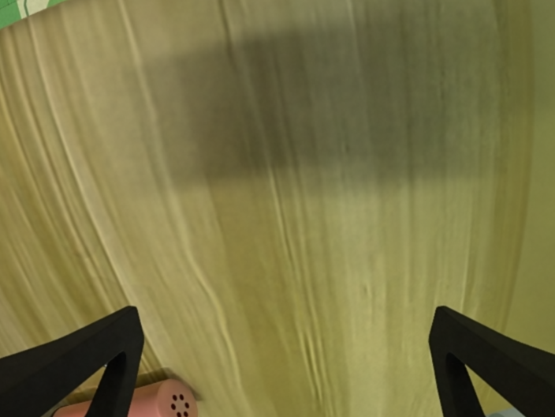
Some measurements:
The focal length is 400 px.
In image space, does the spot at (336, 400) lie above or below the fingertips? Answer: below
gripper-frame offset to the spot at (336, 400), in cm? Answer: 4.5 cm right; 19.2 cm down; 12.5 cm forward
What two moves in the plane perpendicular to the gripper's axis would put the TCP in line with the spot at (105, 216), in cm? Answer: 11.2 cm left; 2.1 cm down
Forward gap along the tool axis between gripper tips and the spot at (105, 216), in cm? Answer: 11.6 cm
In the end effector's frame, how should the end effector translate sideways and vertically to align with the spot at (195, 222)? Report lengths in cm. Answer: 5.3 cm left; 2.3 cm down
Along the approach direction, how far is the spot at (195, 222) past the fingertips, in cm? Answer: 11.5 cm
